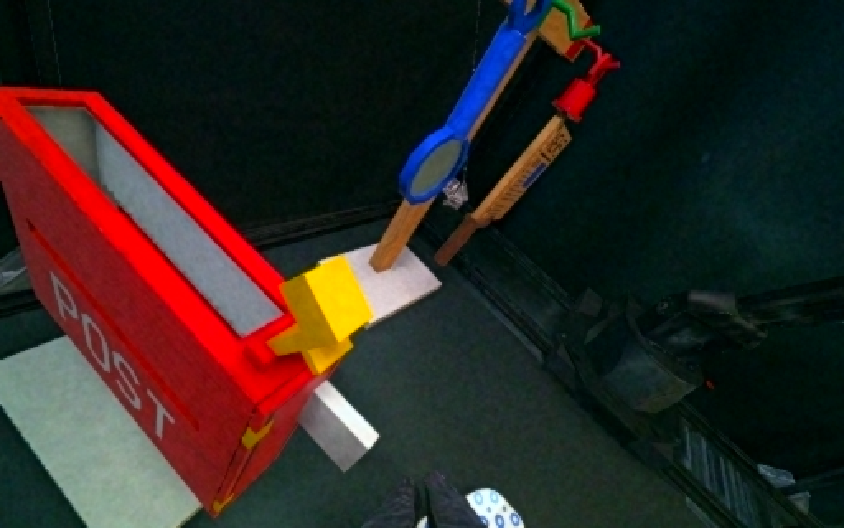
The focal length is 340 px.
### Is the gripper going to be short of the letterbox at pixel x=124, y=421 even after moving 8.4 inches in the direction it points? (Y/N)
N

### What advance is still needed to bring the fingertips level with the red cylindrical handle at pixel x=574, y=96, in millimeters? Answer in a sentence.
The approach-axis offset between the TCP and the red cylindrical handle at pixel x=574, y=96 is 291 millimeters.

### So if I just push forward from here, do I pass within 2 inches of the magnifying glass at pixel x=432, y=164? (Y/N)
N

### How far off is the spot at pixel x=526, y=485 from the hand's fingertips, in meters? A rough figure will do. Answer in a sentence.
The Euclidean distance from the gripper fingertips to the spot at pixel x=526, y=485 is 0.31 meters.

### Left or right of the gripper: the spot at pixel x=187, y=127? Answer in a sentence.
In this image, the spot at pixel x=187, y=127 sits on the gripper's left.

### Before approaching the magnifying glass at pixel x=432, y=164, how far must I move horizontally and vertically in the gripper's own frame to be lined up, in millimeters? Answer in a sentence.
To center the magnifying glass at pixel x=432, y=164 on the tool axis, the gripper moves 8 millimeters right and 97 millimeters up.

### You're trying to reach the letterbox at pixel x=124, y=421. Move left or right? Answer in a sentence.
The side of the gripper that the letterbox at pixel x=124, y=421 is on is the left.

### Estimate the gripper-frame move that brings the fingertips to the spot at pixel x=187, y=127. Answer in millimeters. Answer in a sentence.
Measured from the fingertips in gripper coordinates, the spot at pixel x=187, y=127 lies 179 millimeters left, 124 millimeters up and 192 millimeters forward.

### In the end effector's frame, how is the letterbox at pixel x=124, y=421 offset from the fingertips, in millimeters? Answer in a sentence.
The TCP reaches the letterbox at pixel x=124, y=421 after a tool-frame translation of 191 millimeters left, 62 millimeters down and 99 millimeters forward.

